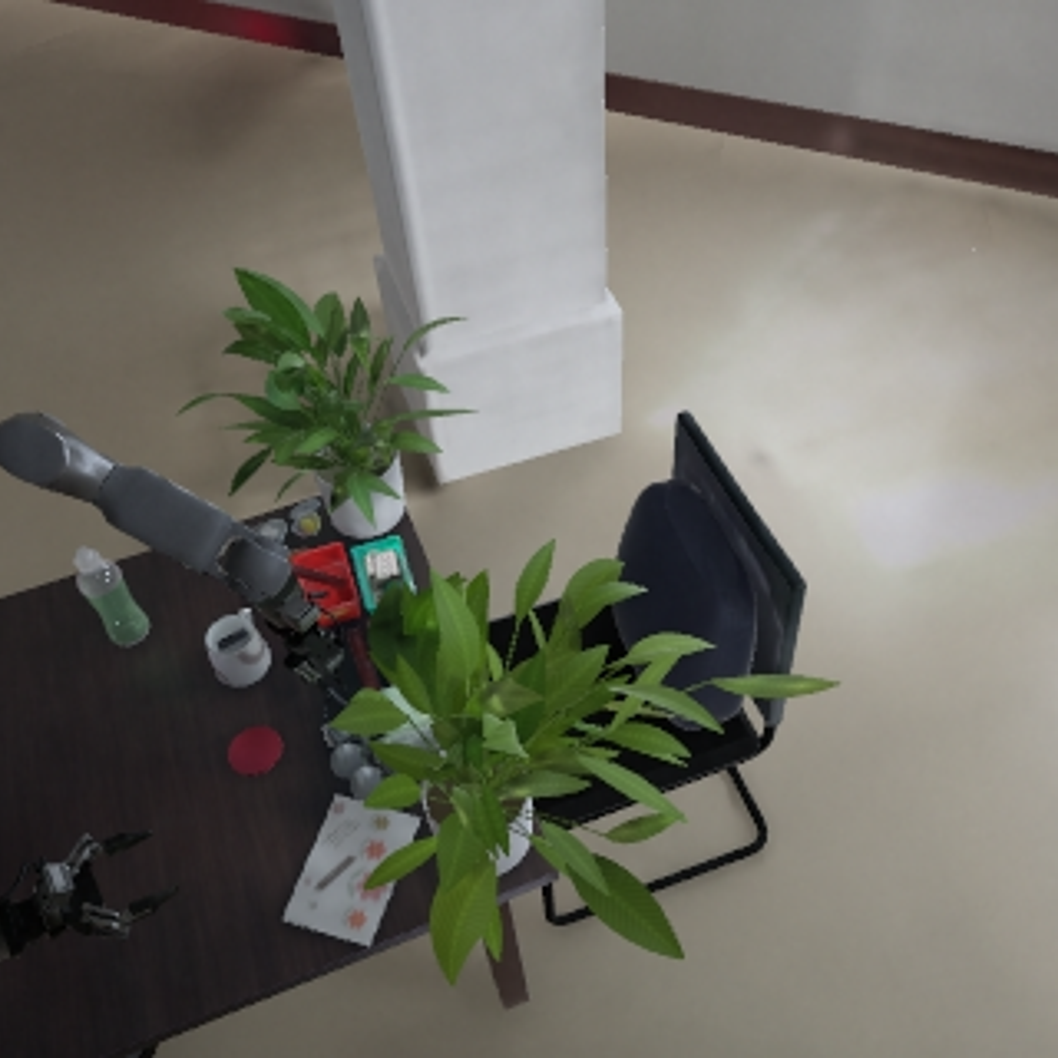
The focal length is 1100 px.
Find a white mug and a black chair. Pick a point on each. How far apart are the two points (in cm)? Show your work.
White mug: pixel (239, 676), depth ≈ 187.8 cm
Black chair: pixel (709, 467), depth ≈ 192.2 cm
Offset across the image ≈ 88.6 cm
Depth offset = 192.2 - 187.8 = 4.4 cm
Total distance = √(offset across the image² + depth offset²) = √(88.6² + 4.4²) = 88.7 cm
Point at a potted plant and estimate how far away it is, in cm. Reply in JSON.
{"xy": [484, 818], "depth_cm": 119.6}
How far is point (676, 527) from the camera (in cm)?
190.9
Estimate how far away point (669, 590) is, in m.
1.885
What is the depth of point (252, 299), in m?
1.847
